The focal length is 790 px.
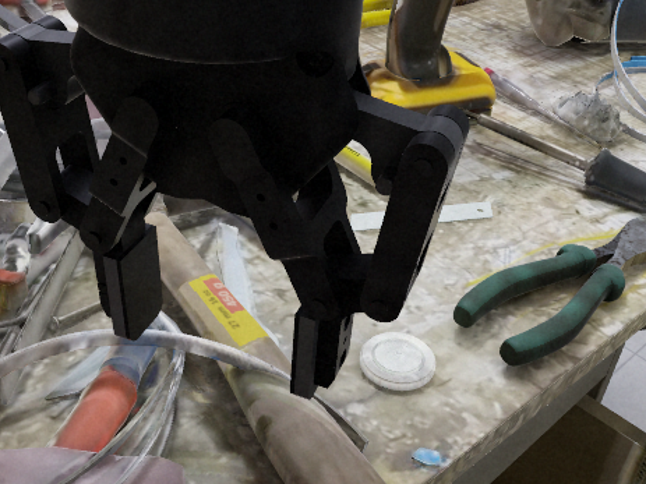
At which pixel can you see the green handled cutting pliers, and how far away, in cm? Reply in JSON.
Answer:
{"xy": [617, 253], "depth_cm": 48.0}

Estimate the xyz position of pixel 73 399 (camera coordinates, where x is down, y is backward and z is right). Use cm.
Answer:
(7.5, -37.4, -11.9)

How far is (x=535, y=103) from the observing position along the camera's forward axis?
65.6 cm

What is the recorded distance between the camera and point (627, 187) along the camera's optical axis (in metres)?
0.544

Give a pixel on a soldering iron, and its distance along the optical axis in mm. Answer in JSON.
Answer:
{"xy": [616, 173], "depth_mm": 547}

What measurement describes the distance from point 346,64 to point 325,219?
1.95 inches

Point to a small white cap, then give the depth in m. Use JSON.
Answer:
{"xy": [396, 371], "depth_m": 0.394}

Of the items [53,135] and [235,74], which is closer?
[235,74]

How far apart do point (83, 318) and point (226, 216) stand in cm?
12.3

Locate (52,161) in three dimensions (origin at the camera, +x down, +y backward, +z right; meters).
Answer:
(-0.025, -0.241, -0.083)

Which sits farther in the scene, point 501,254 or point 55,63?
point 501,254

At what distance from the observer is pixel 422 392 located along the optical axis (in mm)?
393

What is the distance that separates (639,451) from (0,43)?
60.1cm

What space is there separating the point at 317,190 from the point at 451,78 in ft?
1.322

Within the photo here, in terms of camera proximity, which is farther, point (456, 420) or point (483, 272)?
point (483, 272)

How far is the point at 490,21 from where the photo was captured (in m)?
0.835

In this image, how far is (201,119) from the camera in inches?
8.28

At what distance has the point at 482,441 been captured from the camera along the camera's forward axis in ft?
1.222

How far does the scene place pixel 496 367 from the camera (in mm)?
411

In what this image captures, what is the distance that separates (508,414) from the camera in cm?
38.5
